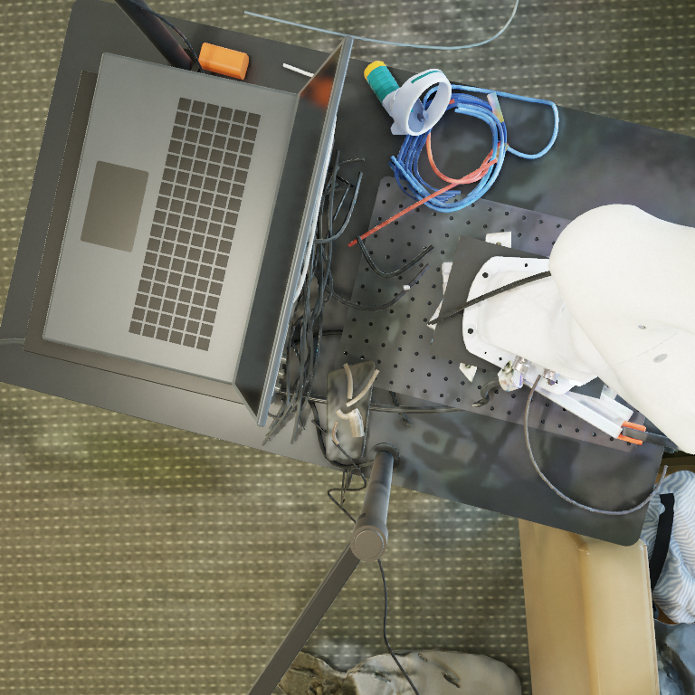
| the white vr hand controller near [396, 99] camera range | 1.0 m |
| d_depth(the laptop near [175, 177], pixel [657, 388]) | 0.3 m |
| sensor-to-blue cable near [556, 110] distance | 1.1 m |
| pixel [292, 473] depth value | 1.8 m |
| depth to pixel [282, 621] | 1.8 m |
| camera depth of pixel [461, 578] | 1.8 m |
